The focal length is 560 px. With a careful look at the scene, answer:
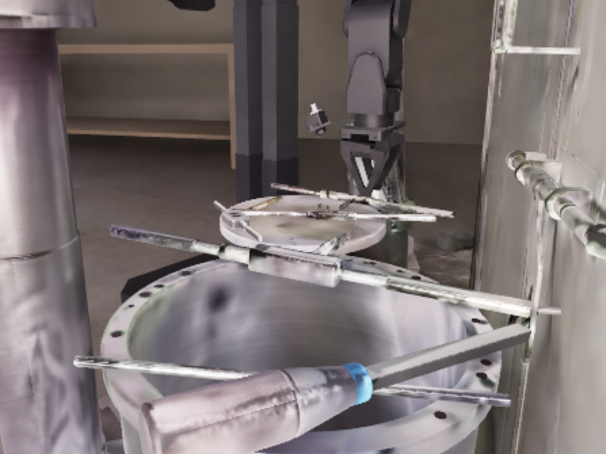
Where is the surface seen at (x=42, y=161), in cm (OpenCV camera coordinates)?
(-36.8, -9.2, 76.6)

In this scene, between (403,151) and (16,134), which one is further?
(403,151)

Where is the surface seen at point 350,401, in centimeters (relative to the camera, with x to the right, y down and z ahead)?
(2.6, 9.7, 31.0)

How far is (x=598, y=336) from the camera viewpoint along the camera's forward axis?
381 mm

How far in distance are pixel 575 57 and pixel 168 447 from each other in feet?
1.47

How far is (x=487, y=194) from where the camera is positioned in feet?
3.54

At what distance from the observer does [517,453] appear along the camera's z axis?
63.3 centimetres

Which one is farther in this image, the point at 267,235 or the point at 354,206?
the point at 354,206

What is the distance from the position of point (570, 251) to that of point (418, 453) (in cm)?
24.0

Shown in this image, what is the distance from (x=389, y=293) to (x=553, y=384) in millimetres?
156

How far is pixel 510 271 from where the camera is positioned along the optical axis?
0.75 metres

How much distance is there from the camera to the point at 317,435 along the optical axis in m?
0.31

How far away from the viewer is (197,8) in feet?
4.44

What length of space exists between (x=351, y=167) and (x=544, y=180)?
0.37 metres

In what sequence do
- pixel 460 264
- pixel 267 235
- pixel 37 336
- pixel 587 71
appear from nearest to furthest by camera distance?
pixel 587 71 → pixel 267 235 → pixel 37 336 → pixel 460 264

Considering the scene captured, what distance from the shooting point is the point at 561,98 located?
1.724 ft

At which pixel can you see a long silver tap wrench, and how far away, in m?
(334, 195), 0.858 m

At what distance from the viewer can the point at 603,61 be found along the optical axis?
0.41 m
